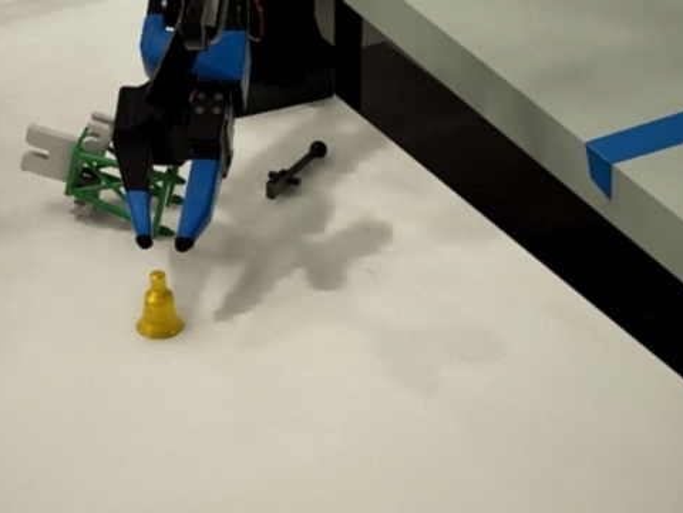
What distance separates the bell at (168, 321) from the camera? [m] 1.12 metres
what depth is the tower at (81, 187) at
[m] 1.22 metres
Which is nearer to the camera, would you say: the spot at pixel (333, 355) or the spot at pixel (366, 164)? the spot at pixel (333, 355)
